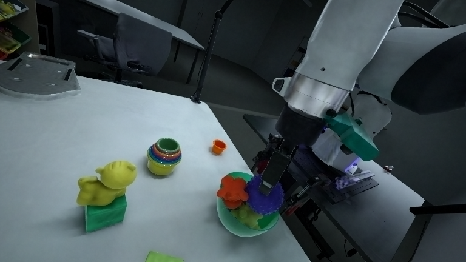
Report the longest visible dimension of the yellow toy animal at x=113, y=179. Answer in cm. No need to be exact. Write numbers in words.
ten centimetres
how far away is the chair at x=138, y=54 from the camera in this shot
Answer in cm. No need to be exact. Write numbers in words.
one hundred forty-three centimetres
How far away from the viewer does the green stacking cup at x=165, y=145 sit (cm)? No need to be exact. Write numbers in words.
forty-five centimetres
